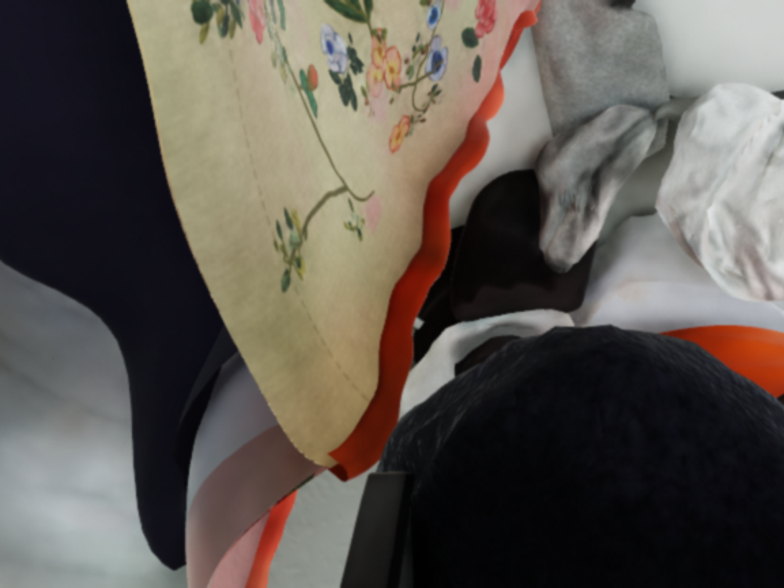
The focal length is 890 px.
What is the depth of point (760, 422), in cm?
11.5
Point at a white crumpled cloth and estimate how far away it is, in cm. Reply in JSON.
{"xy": [749, 151], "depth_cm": 45.8}
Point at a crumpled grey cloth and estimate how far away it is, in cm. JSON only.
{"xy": [596, 153], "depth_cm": 54.3}
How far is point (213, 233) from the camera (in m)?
0.204
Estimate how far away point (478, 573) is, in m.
0.110
